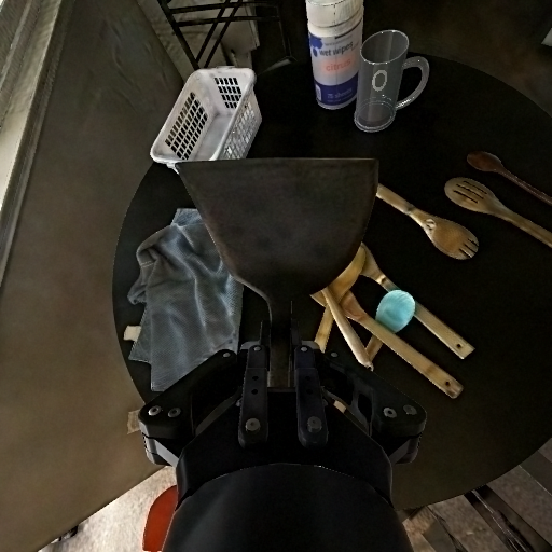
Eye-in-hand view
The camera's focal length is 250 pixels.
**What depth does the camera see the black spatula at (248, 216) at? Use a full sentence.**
The depth of the black spatula at (248, 216) is 12.0 cm.

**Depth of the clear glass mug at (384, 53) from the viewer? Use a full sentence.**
The distance from the camera to the clear glass mug at (384, 53) is 49.8 cm.

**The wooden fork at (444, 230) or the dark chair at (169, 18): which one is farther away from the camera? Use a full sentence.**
For the wooden fork at (444, 230) versus the dark chair at (169, 18), the deeper object is the dark chair.

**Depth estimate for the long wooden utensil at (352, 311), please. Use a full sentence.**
Looking through the camera, the long wooden utensil at (352, 311) is about 46.9 cm away.

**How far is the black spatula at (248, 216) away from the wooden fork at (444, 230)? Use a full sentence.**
As the crow flies, the black spatula at (248, 216) to the wooden fork at (444, 230) is 49.1 cm.

